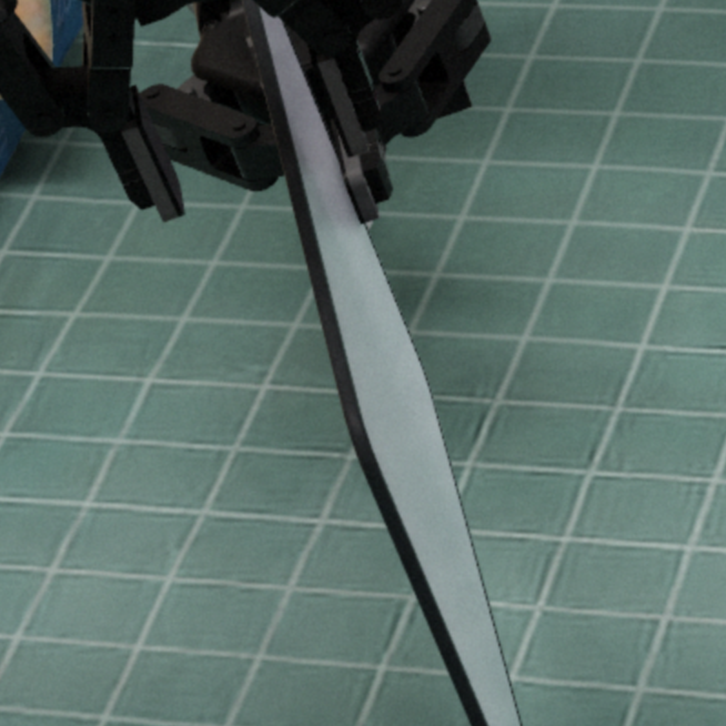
From this vantage point, how far off is the white board at (404, 421) in metres? Leave out the unit.
1.42
Is the spot at pixel (450, 628) nearer to the point the photo was taken from than the spot at pixel (321, 497)?
Yes
Distance from camera to the spot at pixel (381, 473): does it exceed 3 m?
No
Range to the spot at pixel (685, 528) in metres? Leave out the unit.
1.64
what is distance of the spot at pixel (295, 233) to the camera
In metres, please. Leave out the unit.
1.82
